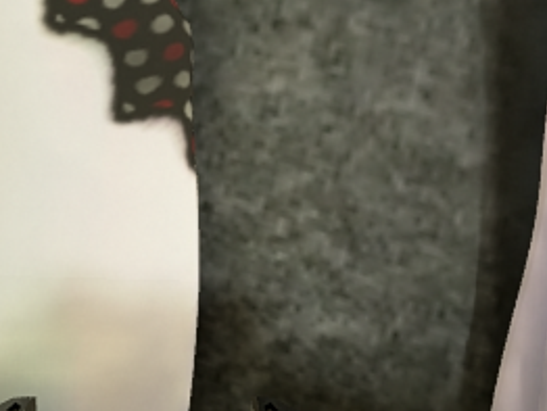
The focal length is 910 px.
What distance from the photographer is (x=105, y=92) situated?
0.603 ft

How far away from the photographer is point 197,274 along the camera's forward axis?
0.186 meters

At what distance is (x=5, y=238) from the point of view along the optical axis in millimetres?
189

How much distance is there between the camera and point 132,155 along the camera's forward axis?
7.26 inches

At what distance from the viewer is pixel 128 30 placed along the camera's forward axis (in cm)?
18.2

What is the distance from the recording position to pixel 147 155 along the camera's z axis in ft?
0.604

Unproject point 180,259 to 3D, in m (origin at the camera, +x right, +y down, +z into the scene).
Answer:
(-0.019, 0.011, 0.186)

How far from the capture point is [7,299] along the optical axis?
0.190m

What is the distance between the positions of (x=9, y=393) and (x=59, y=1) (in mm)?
82

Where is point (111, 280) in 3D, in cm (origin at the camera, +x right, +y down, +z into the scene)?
(-3.4, 1.6, 18.8)

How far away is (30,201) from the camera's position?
0.187 m

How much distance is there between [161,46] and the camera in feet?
0.595

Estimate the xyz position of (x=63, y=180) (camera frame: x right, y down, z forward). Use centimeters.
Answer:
(-4.3, -0.5, 18.6)
